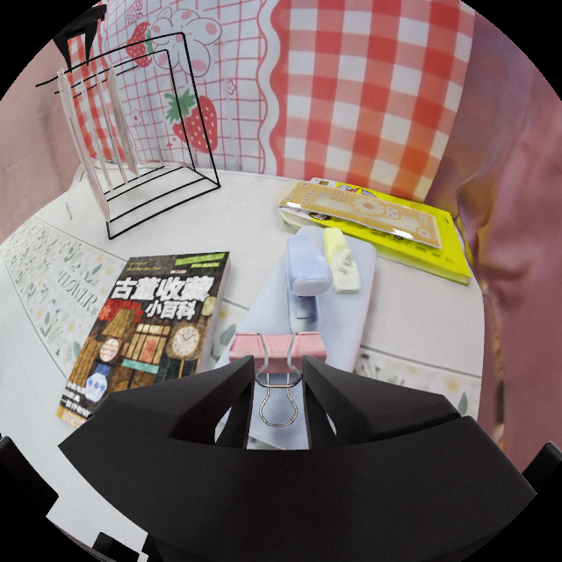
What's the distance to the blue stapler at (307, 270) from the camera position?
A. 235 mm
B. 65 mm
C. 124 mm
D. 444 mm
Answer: C. 124 mm
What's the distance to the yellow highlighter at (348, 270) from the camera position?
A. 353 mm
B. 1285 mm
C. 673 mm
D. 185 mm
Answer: D. 185 mm
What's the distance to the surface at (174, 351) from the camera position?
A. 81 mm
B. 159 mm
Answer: B. 159 mm
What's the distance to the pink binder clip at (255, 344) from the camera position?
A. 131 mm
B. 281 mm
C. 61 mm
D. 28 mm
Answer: A. 131 mm
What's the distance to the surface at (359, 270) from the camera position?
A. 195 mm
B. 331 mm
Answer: A. 195 mm
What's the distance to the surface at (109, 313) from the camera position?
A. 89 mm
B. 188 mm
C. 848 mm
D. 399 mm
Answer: B. 188 mm
